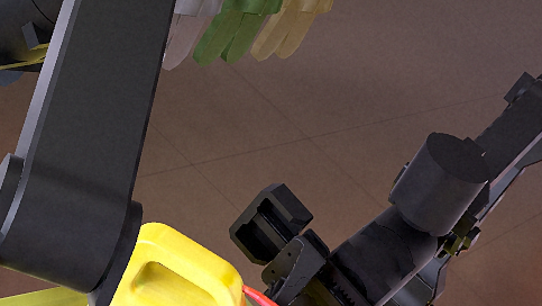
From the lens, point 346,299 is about 76.4 cm away.
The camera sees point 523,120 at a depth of 93.6 cm.
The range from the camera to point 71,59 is 37.3 cm.
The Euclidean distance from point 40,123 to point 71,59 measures 3.2 cm.
